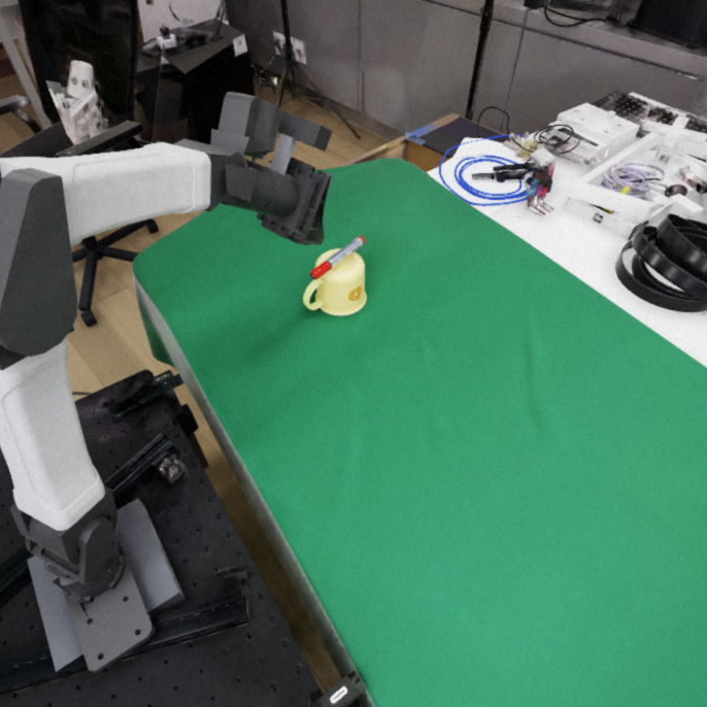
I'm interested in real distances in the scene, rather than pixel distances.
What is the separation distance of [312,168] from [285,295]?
1.076 ft

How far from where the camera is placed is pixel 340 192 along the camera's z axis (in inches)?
45.65

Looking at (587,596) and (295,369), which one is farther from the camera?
(295,369)

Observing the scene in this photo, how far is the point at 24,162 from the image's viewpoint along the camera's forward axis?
35.5cm

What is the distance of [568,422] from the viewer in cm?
77.0

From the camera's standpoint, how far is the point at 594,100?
184.4cm

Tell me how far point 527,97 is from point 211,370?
1.840 meters

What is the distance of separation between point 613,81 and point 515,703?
193.7 centimetres

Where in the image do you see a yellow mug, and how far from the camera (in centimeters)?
[346,277], 85.2 centimeters

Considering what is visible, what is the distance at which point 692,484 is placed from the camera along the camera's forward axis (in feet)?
2.315

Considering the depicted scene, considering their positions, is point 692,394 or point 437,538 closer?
point 437,538

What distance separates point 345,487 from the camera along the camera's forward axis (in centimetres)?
69.9

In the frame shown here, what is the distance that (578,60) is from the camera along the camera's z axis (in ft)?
5.937

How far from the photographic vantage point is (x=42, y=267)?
13.30 inches

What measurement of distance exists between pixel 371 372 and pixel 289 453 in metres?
0.194

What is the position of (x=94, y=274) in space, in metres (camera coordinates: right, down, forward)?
(-1.011, -0.307, 1.933)

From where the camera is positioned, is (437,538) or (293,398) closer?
(437,538)

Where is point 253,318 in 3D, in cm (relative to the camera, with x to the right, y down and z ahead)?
(-18.2, -6.3, 90.6)
